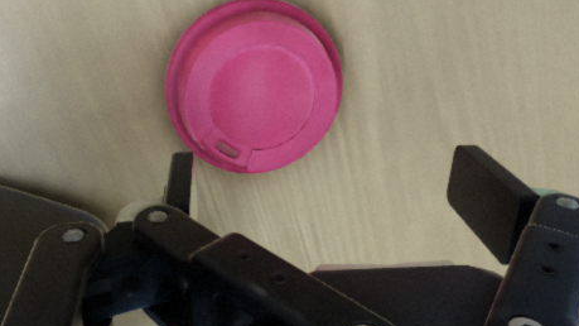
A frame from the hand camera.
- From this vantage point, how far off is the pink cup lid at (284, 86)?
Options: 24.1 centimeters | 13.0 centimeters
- 24.1 centimeters
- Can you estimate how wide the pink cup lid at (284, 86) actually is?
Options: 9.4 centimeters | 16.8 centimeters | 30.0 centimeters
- 9.4 centimeters
